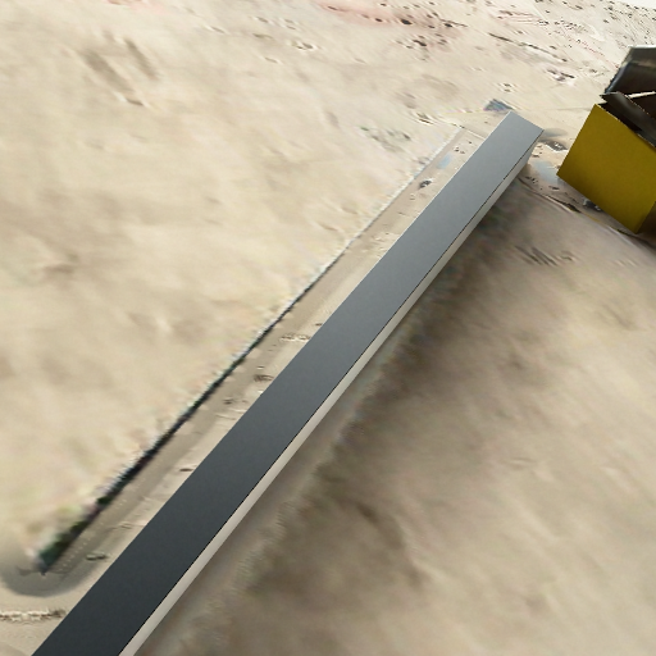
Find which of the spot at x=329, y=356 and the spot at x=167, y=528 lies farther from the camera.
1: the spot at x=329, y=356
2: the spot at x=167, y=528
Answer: 1
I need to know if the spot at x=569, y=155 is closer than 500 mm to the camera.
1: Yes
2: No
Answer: 2
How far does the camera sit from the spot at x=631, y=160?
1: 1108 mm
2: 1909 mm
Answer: 1
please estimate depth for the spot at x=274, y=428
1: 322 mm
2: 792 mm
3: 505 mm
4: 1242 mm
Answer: 2
